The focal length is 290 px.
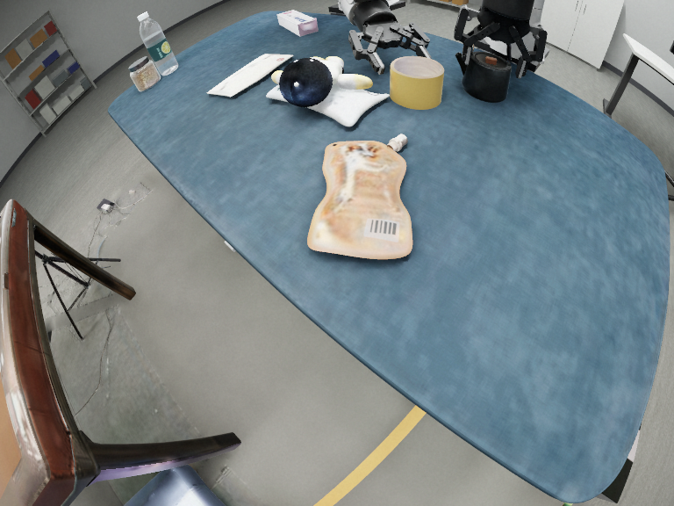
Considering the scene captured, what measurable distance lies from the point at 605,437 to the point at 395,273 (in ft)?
1.048

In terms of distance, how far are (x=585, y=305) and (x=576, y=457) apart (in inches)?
6.80

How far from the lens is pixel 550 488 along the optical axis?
0.167 metres

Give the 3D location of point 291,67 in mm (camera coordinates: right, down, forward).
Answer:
(-65, -266, 356)

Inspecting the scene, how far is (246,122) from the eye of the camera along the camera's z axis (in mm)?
453

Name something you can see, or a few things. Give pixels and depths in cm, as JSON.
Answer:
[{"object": "orange spouted pouch", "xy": [368, 191], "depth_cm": 32.5}, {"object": "clear water bottle", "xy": [164, 60], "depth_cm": 60.8}, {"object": "white packet", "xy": [251, 76], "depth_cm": 51.2}, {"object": "black kettle", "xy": [476, 75], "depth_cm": 39.4}, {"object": "yellow tape roll", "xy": [424, 83], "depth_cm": 37.9}, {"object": "long white box", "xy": [297, 25], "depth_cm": 60.2}]

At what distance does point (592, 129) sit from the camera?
0.381 m

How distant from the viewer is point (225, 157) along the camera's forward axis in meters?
0.415

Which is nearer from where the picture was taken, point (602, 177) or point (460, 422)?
point (460, 422)

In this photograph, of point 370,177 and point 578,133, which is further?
point 578,133

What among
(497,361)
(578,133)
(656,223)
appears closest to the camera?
(497,361)

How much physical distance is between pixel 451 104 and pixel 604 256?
33.5 centimetres

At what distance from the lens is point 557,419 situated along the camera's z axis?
0.201 metres

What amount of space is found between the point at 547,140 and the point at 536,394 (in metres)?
0.391

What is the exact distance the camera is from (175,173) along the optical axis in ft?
1.369

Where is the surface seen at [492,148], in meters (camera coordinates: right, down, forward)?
(0.229, -0.154, 0.369)

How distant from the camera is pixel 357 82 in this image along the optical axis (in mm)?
409

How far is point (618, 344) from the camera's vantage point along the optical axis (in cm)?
21.9
